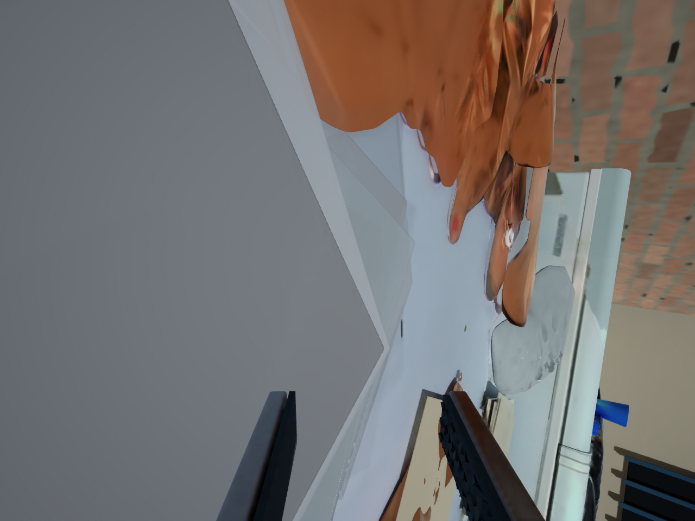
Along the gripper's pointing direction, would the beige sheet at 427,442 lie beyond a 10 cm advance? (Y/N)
Y
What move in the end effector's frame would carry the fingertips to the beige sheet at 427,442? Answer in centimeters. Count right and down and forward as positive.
6.9, 16.1, 19.4
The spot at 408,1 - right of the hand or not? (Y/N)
Y
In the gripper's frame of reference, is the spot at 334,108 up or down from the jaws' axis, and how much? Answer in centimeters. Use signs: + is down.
-11.5
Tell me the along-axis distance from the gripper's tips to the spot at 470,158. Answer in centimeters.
26.4
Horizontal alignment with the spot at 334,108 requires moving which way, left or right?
left
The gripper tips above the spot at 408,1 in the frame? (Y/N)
N
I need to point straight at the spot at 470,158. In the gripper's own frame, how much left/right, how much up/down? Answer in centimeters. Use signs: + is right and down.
11.5, -10.4
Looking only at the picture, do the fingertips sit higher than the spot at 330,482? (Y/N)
Y
